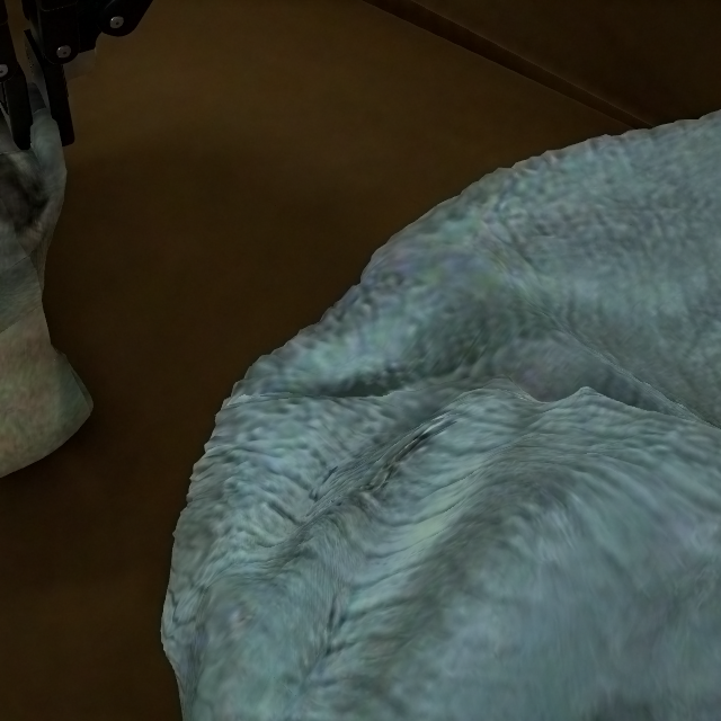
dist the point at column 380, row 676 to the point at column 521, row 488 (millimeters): 37
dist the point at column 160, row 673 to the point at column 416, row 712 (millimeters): 322
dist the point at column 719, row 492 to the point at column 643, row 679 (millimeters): 34
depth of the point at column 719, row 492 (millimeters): 278
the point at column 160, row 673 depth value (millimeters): 583
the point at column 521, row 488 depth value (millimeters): 283
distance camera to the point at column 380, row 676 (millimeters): 278
